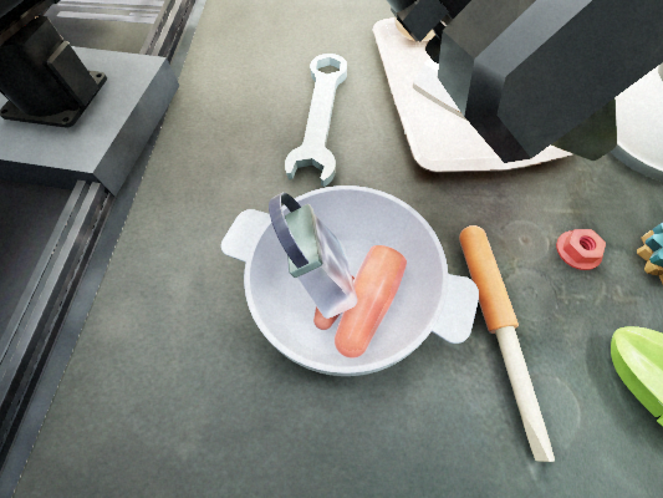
The camera is separated from the orange gear located at column 646, row 250 by 0.26 m.
The camera is separated from the red nut located at column 587, row 237 by 0.26 m.
Seen from the camera, of point column 20, row 413 and point column 77, row 244 the further one is point column 77, row 244.
The estimated depth of point column 217, row 283 from the camera is 0.27 m.
Checking point column 453, row 272 against point column 41, row 197, the one with less depth is point column 453, row 272.
Along the camera's viewing axis, point column 98, row 319 is 0.26 m out.
